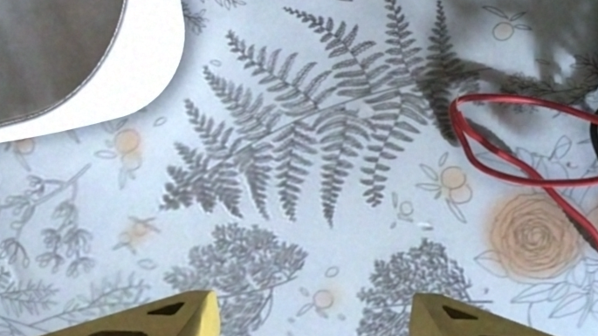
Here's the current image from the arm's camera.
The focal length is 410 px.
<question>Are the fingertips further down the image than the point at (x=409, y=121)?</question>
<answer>Yes.</answer>
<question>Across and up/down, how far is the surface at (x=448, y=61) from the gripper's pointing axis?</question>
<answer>55 mm to the right; 32 mm up.</answer>
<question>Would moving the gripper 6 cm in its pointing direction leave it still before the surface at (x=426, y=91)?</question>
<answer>Yes.</answer>
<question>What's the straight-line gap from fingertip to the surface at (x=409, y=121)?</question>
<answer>114 mm.</answer>
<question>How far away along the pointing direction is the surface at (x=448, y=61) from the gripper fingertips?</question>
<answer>117 mm.</answer>
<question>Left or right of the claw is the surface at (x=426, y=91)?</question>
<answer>Right.</answer>
